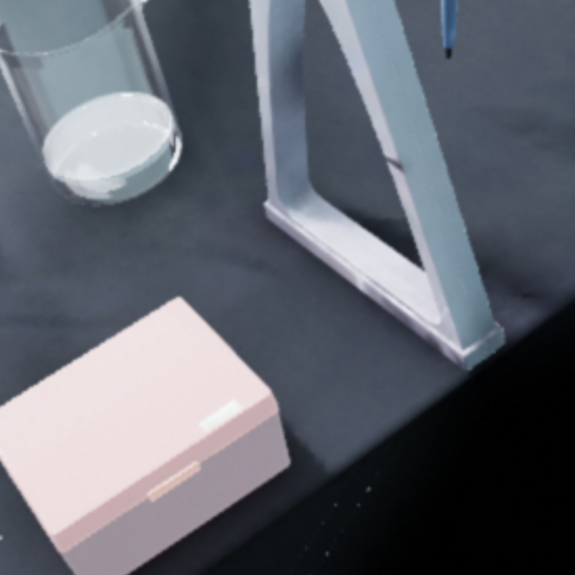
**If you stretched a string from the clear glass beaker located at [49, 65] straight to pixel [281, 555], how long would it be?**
290 millimeters.

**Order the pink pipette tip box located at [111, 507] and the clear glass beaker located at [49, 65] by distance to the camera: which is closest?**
The pink pipette tip box.

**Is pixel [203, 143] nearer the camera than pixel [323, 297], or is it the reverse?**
Pixel [323, 297].

